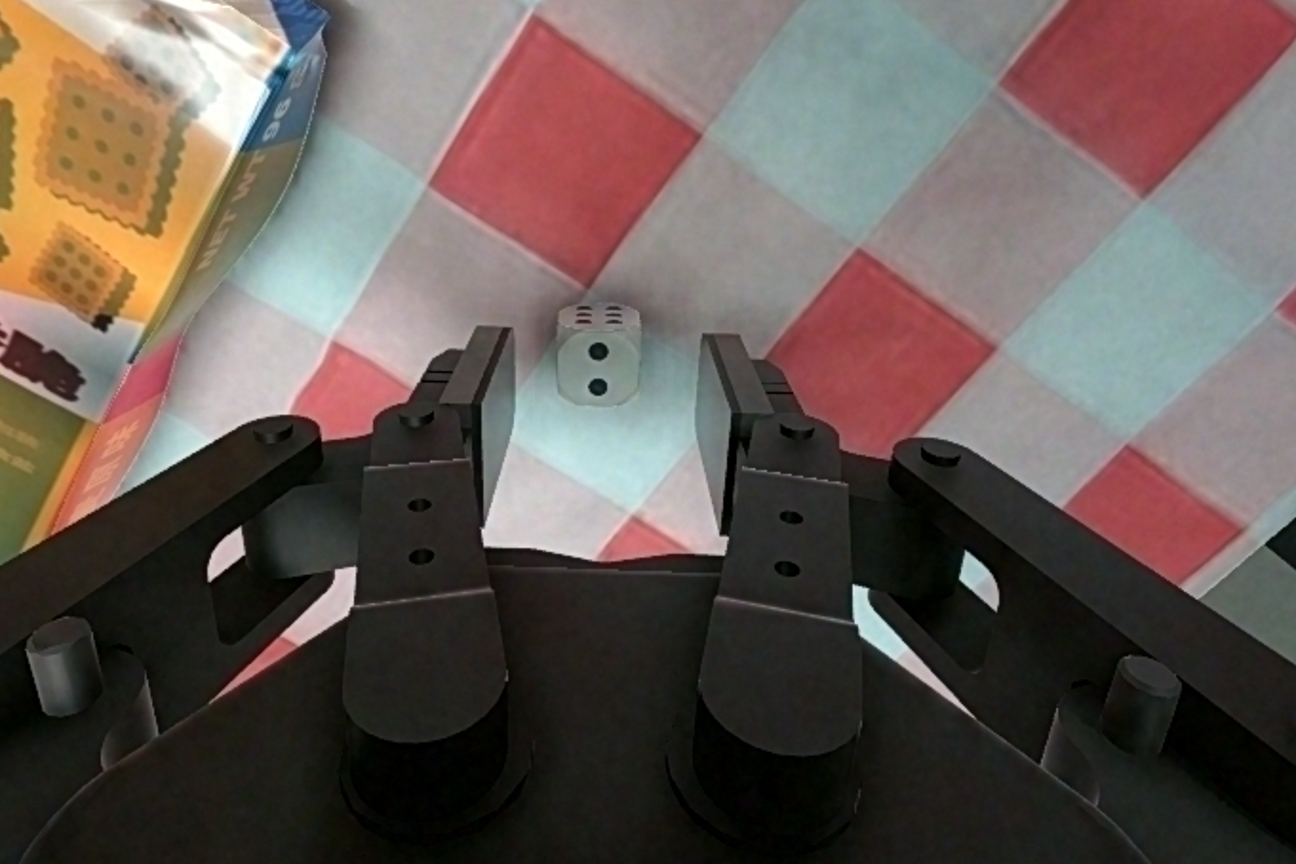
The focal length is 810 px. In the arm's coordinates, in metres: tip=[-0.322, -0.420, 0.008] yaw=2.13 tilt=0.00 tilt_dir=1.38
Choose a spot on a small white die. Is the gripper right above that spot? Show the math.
Small white die: at (600, 332)
Going straight down, the gripper lands at: (606, 370)
Error right in the picture ~ -0.002 m
Error up in the picture ~ 0.008 m
Picture right, in the arm's axes = (cos(yaw), sin(yaw)) = (cos(2.13), sin(2.13)) = (-0.531, 0.848)
Picture up, in the arm's axes = (-sin(yaw), cos(yaw)) = (-0.848, -0.531)
Move = error right * picture right + error up * picture up = -0.002 * (-0.531, 0.848) + 0.008 * (-0.848, -0.531) = (-0.006, -0.006) m
Goal = tip + move = (-0.322, -0.420) + (-0.006, -0.006) = (-0.328, -0.426) m
Length of the move = sqrt((-0.006)**2 + (-0.006)**2) = 0.008 m
Lined up (within 0.02 m)? 0.008 < 0.02, so yes
